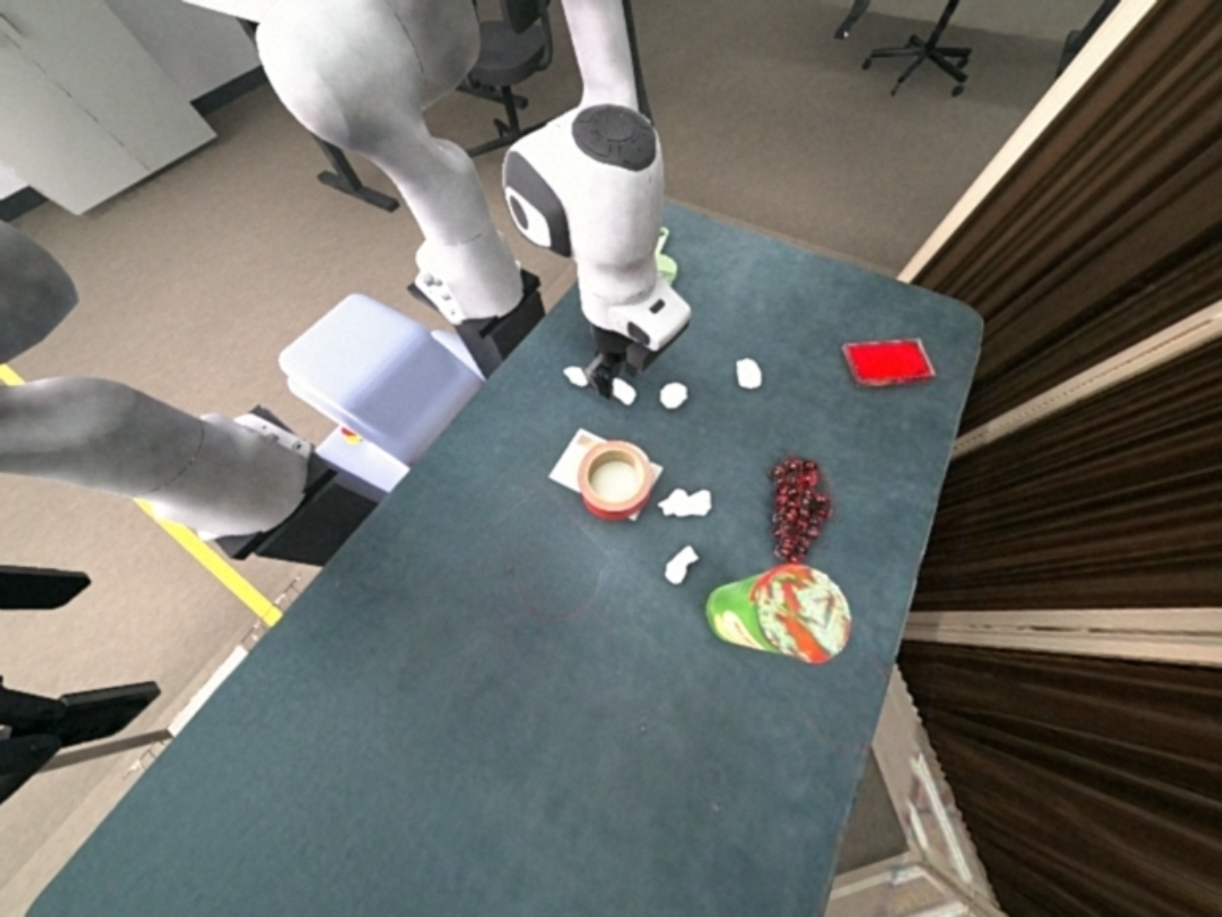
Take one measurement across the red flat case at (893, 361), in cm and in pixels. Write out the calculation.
Physical size: about 13.3 cm
Edges: (848, 365), (928, 359)
Size in the image = sqrt((928 - 848)^2 + (365 - 359)^2) = 80 px
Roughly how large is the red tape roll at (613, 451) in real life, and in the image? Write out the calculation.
Physical size: about 11.1 cm
Edges: (614, 441), (614, 518)
Size in the image = 518 - 441 = 77 px
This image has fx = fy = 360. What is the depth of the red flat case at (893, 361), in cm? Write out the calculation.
Depth = focal length * physical size / size in the image = 360 * 13.3 / 80 = 59.9 cm
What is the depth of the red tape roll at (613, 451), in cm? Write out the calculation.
Depth = focal length * physical size / size in the image = 360 * 11.1 / 77 = 51.9 cm
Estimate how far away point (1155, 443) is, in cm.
53.6
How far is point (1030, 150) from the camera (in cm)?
73.9
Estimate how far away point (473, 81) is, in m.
1.625
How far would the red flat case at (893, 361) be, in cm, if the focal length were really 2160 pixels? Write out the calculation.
Depth = focal length * physical size / size in the image = 2160 * 13.3 / 80 = 359.1 cm
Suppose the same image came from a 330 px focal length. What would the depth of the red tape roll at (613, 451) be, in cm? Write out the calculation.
Depth = focal length * physical size / size in the image = 330 * 11.1 / 77 = 47.6 cm
